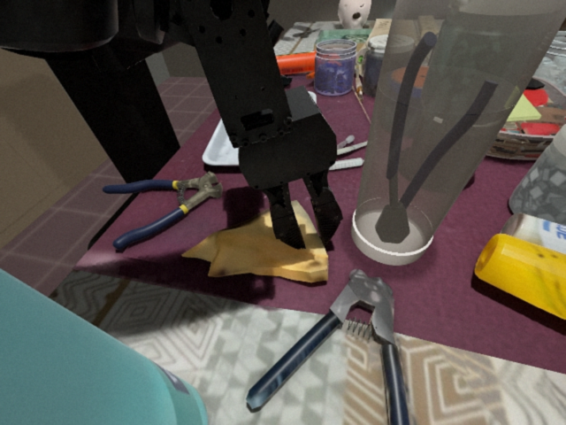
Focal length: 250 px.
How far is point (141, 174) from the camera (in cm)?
86.1
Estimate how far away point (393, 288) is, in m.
0.298
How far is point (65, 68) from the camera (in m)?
0.632
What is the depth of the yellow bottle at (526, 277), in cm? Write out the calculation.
Actual span ~ 5.7 cm
Endpoints: (518, 297), (541, 246)
Apparent span = sqrt((541 - 518)**2 + (297 - 246)**2) = 56 px
Depth = focal length * actual span / apparent span = 250 * 5.7 / 56 = 25.4 cm
